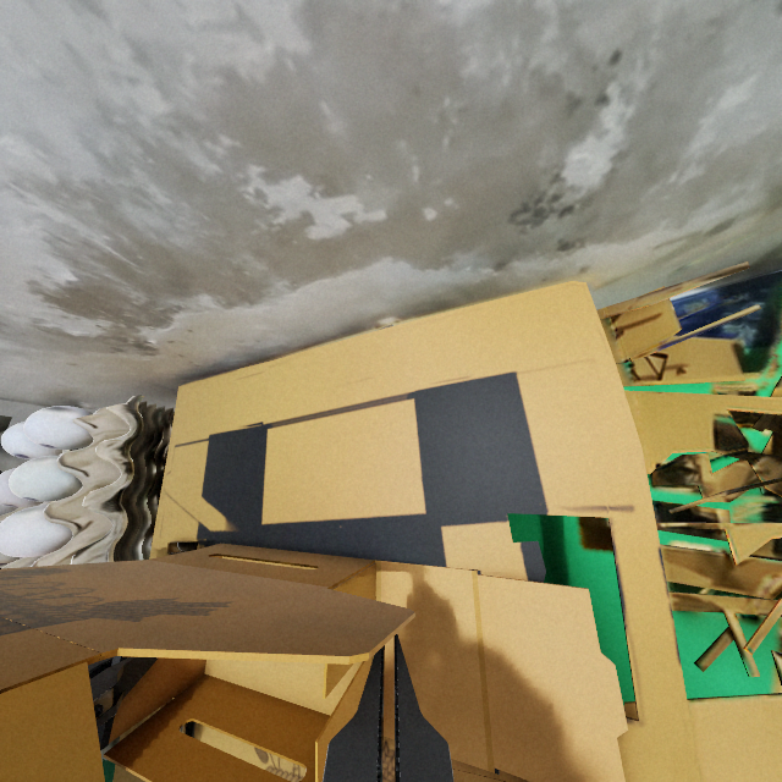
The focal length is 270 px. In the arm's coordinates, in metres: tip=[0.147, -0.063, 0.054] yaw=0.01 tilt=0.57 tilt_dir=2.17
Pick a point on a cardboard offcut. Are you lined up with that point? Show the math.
Cardboard offcut: at (673, 290)
Spot straight below the gripper: (394, 610)
Offset right in the image ≈ 0.214 m
Offset up in the image ≈ 0.209 m
Image right, in the arm's axes = (cos(yaw), sin(yaw)) = (cos(0.01), sin(0.01)) = (1.000, 0.010)
Image up, in the arm's axes = (-sin(yaw), cos(yaw)) = (-0.010, 1.000)
Move = offset right × image right + offset up × image up = 0.214 × (1.000, 0.010) + 0.209 × (-0.010, 1.000) = (0.212, 0.211) m
New position = tip + move = (0.147, -0.063) + (0.212, 0.211) = (0.359, 0.148) m
Distance to move = √(0.212² + 0.211²) = 0.299 m
Lined up (within 0.02 m)? 0.299 ≥ 0.02, so no
